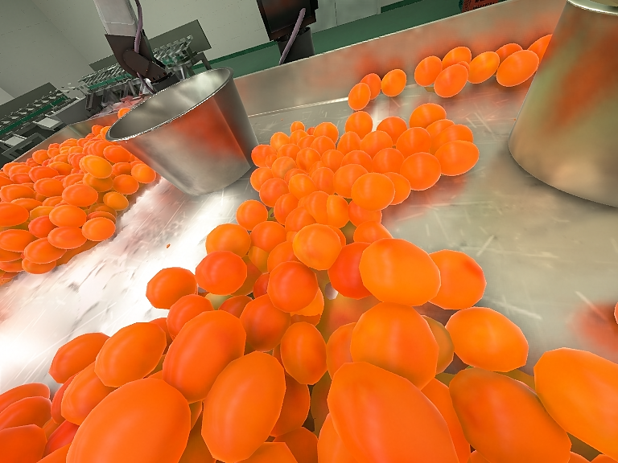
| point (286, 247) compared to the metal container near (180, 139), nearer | Point (286, 247). |
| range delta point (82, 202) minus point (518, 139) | 99 mm. |
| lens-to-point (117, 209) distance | 279 mm. |
